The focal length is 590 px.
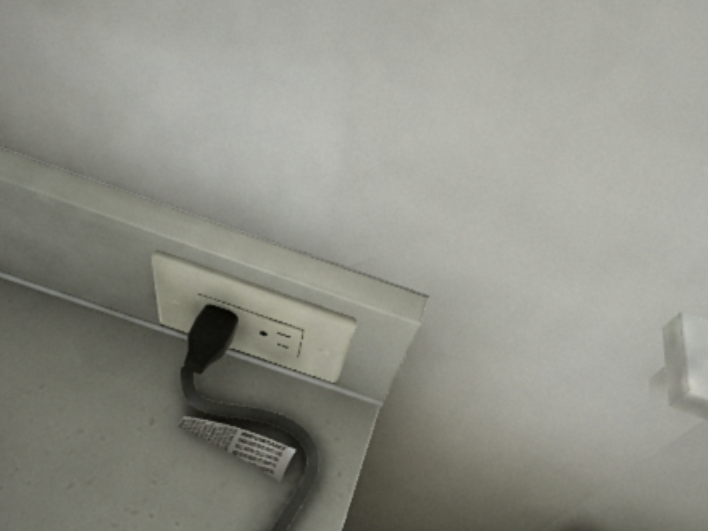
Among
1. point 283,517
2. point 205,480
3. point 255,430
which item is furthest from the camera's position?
point 255,430

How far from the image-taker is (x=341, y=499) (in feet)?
1.20

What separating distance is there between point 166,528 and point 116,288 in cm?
15.2

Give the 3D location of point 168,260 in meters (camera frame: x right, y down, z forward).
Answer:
(-0.106, -0.003, 0.350)

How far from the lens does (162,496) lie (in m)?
0.35

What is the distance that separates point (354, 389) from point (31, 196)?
22.8 cm

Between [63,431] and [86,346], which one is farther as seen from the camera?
[86,346]

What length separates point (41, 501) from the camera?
0.34m

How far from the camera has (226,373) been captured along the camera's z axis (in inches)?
15.99

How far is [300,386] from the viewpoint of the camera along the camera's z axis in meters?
0.41

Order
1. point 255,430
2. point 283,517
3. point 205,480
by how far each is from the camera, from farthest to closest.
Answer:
point 255,430 → point 205,480 → point 283,517

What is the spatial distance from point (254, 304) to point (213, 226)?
0.05 metres

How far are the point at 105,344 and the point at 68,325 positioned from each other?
0.094ft

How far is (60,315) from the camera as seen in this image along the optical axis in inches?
16.26

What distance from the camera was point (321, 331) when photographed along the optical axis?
0.36 meters

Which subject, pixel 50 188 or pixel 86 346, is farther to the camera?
pixel 86 346

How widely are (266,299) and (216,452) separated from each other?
0.10 metres

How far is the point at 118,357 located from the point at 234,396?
8.0 centimetres

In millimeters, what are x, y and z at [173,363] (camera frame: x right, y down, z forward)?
(-120, 66, 404)

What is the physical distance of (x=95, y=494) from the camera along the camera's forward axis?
13.66 inches

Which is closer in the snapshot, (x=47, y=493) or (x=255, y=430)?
(x=47, y=493)

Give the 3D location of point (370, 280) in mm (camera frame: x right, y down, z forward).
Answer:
(9, 9, 347)

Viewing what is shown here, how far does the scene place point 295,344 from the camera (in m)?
0.37
